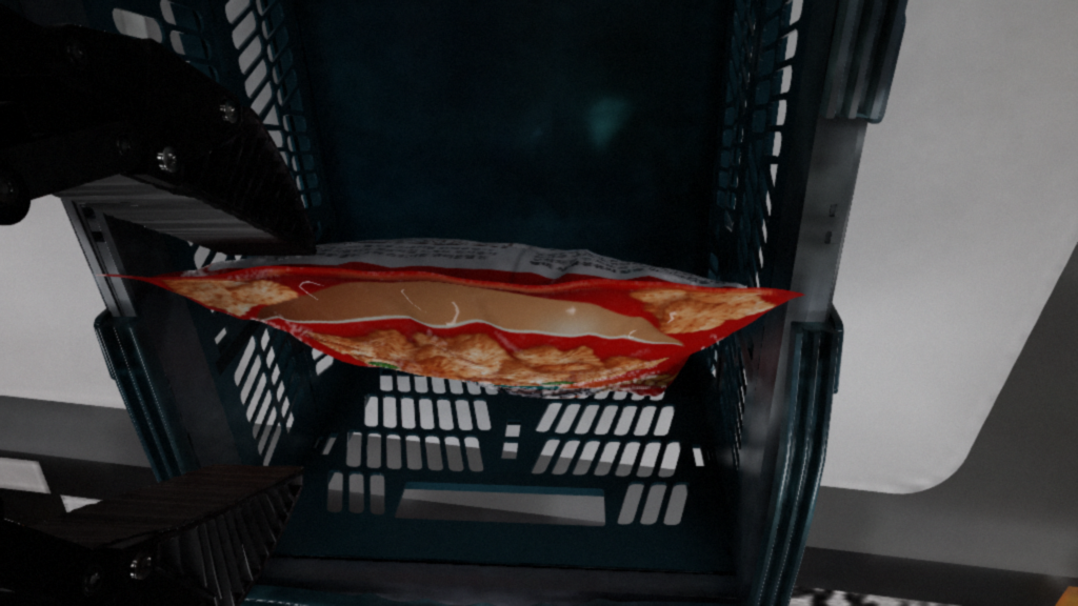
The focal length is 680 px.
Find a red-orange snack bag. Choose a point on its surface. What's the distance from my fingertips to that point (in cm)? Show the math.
Where the fingertips would meet: pixel (272, 359), depth ≈ 18.9 cm
Red-orange snack bag: pixel (473, 324), depth ≈ 18.2 cm
Ahead = object depth − fingertip depth = 18.2 − 18.9 = -0.7 cm
Right of the fingertips ≈ 5.6 cm
Down from the fingertips ≈ -1.0 cm
Distance = √(ahead² + right² + down²) = √((-0.7)² + 5.6² + (-1.0)²) = 5.7 cm
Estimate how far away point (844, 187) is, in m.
0.158
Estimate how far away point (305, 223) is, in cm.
18.0
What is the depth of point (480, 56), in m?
0.297
